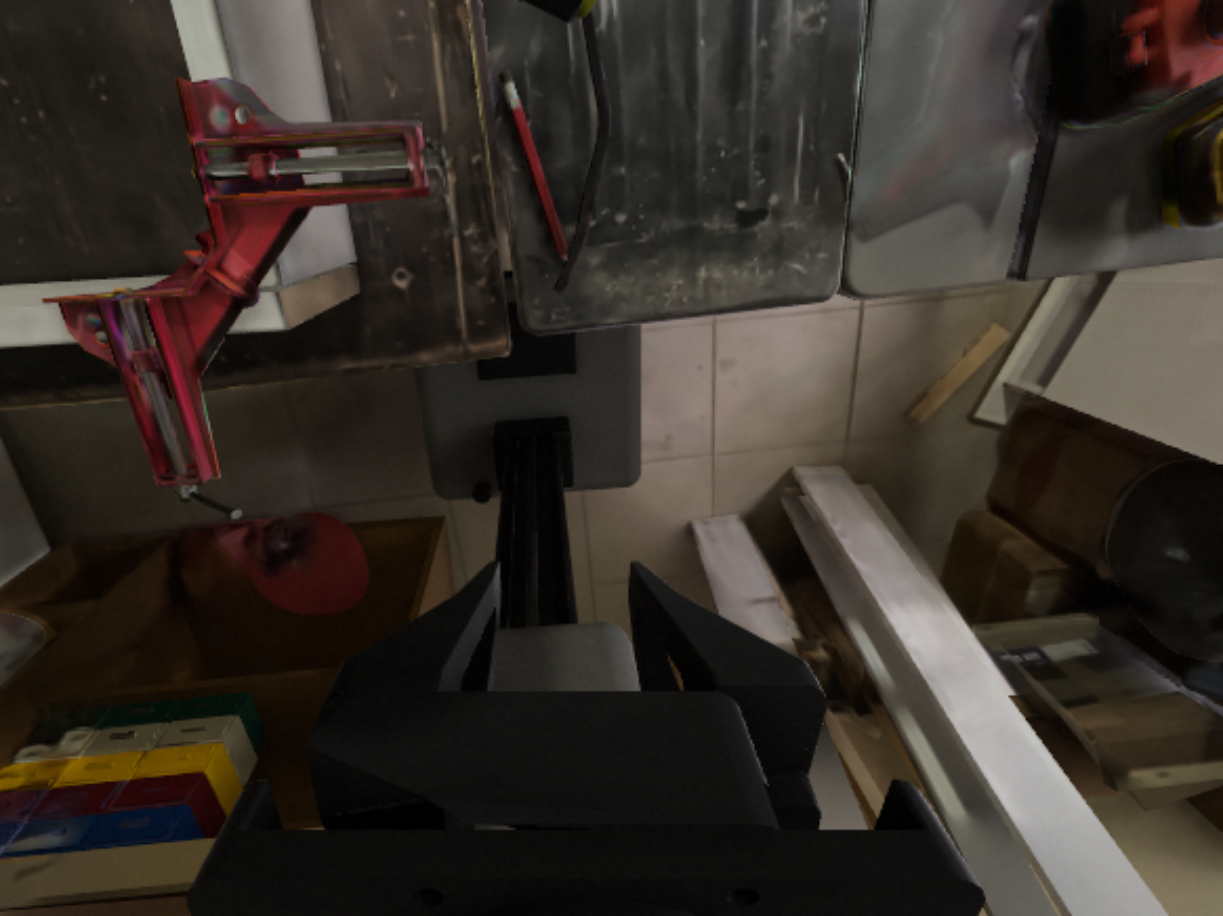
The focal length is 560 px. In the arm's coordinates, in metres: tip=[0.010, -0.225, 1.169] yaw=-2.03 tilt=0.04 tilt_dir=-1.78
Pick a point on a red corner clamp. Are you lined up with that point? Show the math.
Red corner clamp: at (263, 215)
Going straight down, the gripper lands at: (534, 257)
Gap right in the picture ≈ -0.130 m
Gap up in the picture ≈ 0.104 m
Picture right, in the arm's axes = (cos(yaw), sin(yaw)) = (cos(-2.03), sin(-2.03)) = (-0.443, -0.896)
Picture up, in the arm's axes = (-sin(yaw), cos(yaw)) = (0.896, -0.443)
Move = gap right * picture right + gap up * picture up = -0.130 * (-0.443, -0.896) + 0.104 * (0.896, -0.443) = (0.151, 0.070) m
New position = tip + move = (0.010, -0.225) + (0.151, 0.070) = (0.161, -0.155) m
Distance to move = sqrt(0.151^2 + 0.070^2) = 0.166 m
Lined up (within 0.02 m)? 0.166 >= 0.02, so no
